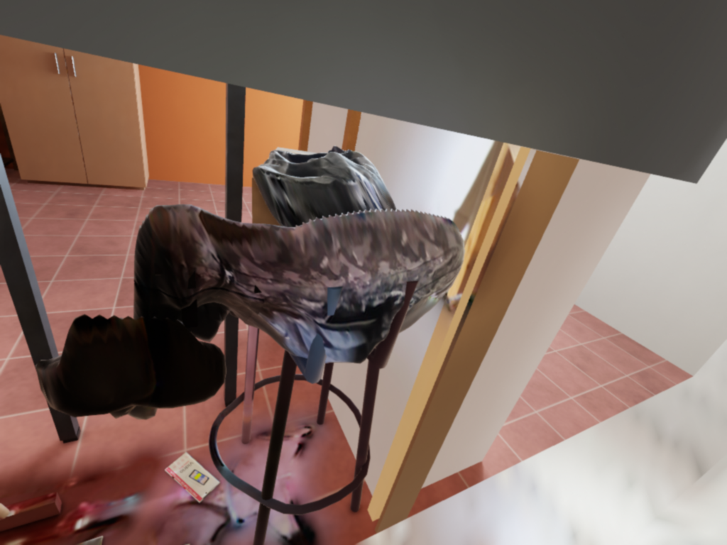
Q1. Is it the stool at (287, 379) or the camouflage clothing at (236, 262) that's farther from the camera?
[A] the stool [B] the camouflage clothing
A1. [A]

Q2. Is it point (431, 265) or point (70, 419) that's farther from the camera?
[A] point (70, 419) [B] point (431, 265)
A2. [A]

Q3. Is it point (182, 362) or point (42, 329) that's farther from the camera?
[A] point (182, 362) [B] point (42, 329)
A3. [B]

Q4. Give me the range from the camera to point (348, 251).
[A] 7.4 in [B] 28.0 in [C] 11.5 in [D] 18.0 in
A4. [D]

